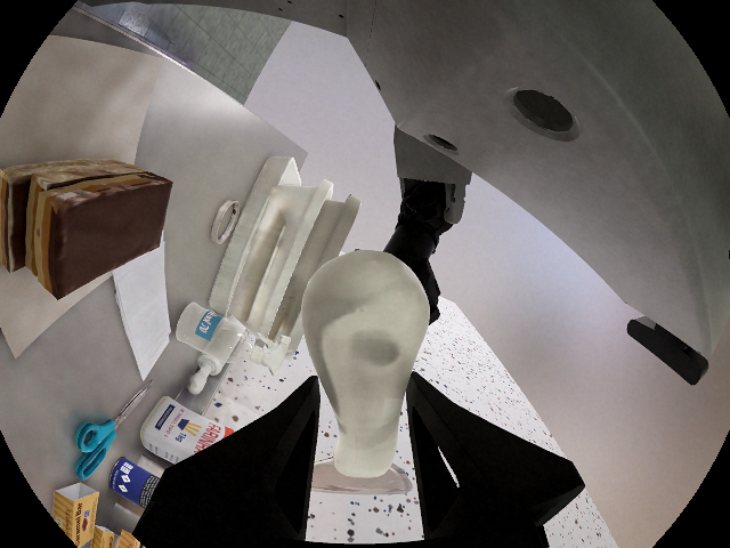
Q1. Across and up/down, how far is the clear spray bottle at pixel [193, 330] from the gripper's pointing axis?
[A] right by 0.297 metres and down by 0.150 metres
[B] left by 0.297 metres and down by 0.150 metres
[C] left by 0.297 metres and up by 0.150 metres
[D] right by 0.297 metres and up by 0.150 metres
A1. [B]

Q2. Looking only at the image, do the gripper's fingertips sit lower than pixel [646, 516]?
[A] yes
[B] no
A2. [B]

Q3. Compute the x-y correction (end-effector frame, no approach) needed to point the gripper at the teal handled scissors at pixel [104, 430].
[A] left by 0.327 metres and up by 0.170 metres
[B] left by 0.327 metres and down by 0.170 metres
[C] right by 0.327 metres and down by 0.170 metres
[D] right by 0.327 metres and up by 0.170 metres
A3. [B]

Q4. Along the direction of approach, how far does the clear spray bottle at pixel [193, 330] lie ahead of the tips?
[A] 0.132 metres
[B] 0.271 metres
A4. [B]

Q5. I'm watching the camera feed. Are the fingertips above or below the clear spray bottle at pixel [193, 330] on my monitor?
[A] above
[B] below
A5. [B]

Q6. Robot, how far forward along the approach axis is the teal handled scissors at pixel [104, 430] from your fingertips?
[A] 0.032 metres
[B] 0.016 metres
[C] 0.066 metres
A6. [A]

